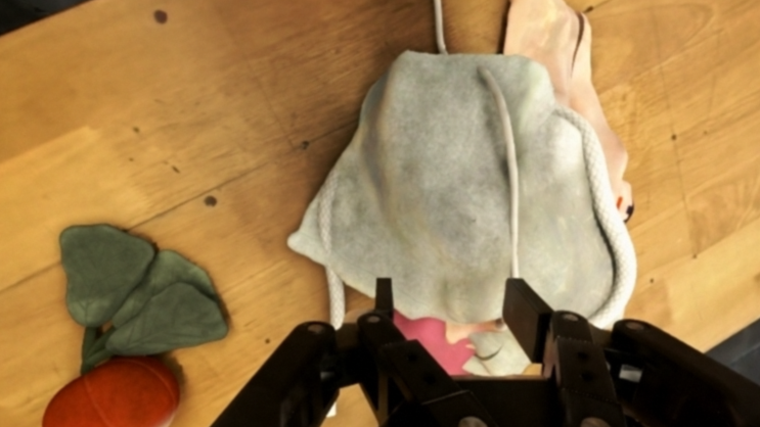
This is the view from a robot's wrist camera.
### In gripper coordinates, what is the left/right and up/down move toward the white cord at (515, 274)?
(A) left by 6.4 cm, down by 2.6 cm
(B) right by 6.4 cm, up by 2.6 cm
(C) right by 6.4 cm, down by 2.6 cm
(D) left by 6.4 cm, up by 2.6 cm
C

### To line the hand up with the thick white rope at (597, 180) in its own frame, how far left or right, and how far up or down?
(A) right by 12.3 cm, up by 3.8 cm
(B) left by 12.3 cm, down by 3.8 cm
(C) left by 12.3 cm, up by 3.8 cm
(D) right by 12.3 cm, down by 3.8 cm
A

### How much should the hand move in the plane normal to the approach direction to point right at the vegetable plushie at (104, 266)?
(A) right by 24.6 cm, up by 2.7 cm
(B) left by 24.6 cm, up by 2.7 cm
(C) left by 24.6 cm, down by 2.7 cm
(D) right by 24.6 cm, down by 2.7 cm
C

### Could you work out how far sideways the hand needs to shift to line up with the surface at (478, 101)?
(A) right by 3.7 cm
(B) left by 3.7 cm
A

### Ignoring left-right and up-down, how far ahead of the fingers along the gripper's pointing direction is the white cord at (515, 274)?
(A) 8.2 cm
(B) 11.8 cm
A

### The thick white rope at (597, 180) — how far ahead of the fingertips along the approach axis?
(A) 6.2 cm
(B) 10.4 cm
B

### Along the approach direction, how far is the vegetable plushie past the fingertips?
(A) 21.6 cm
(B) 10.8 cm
B

